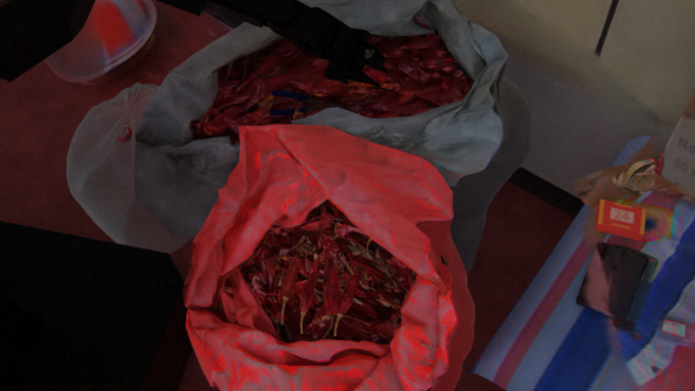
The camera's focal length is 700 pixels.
**Question:** Determine whether the dark flat case is wider than 0.08 m.
**Answer:** Yes.

**Question:** how far away is the small red yellow box @ (624, 215) from the dark flat case @ (626, 273)
**Answer:** About 0.12 m.

**Question:** Give the depth of the dark flat case relative to the camera.
**Answer:** About 1.32 m.

